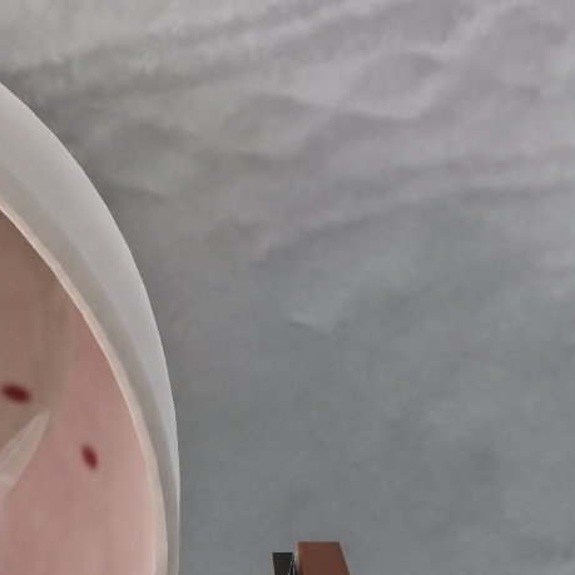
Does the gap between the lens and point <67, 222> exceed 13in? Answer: No.
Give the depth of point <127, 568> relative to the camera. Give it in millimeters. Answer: 167mm.
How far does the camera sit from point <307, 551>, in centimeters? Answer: I'd say 12.2cm.
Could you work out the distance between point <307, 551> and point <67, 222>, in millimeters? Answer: That's roughly 41mm.
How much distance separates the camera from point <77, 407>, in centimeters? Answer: Depth: 18.9cm.
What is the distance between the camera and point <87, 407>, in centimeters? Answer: The camera is 18.8cm from point <87, 407>.
